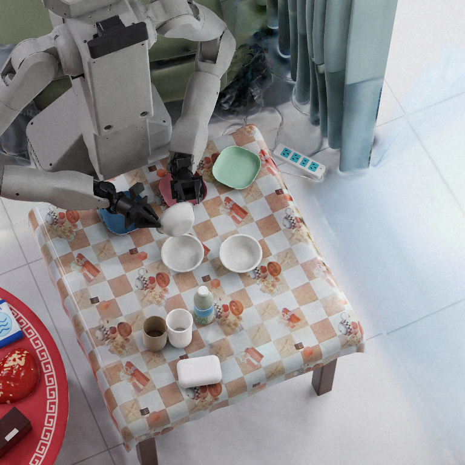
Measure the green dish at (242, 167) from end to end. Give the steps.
Physical size ≈ 13.9 cm
Endpoints: (217, 157), (255, 176)
Size in pixels = √((255 - 217)² + (176 - 157)²) = 42 px
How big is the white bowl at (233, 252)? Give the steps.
Physical size ≈ 13.5 cm
Endpoints: (219, 253), (262, 253)
Size in pixels = 262 - 219 = 43 px
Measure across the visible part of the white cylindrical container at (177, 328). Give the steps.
Physical size ≈ 7.4 cm
Endpoints: (167, 328), (191, 328)
Size in pixels = 191 - 167 = 24 px
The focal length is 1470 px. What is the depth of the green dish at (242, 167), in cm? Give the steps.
Distance = focal length · physical size / size in pixels = 1470 · 13.9 / 42 = 486.5 cm
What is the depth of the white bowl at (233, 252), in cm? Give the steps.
Distance = focal length · physical size / size in pixels = 1470 · 13.5 / 43 = 461.5 cm
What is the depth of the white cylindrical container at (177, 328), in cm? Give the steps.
Distance = focal length · physical size / size in pixels = 1470 · 7.4 / 24 = 453.2 cm
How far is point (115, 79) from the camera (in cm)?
428.7
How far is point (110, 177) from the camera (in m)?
4.888
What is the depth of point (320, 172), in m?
5.405
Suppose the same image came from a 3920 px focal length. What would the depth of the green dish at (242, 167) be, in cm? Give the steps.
Distance = focal length · physical size / size in pixels = 3920 · 13.9 / 42 = 1297.3 cm
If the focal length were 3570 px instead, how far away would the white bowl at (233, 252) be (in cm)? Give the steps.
Distance = focal length · physical size / size in pixels = 3570 · 13.5 / 43 = 1120.8 cm
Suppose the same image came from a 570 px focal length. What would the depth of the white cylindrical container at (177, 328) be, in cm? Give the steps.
Distance = focal length · physical size / size in pixels = 570 · 7.4 / 24 = 175.8 cm
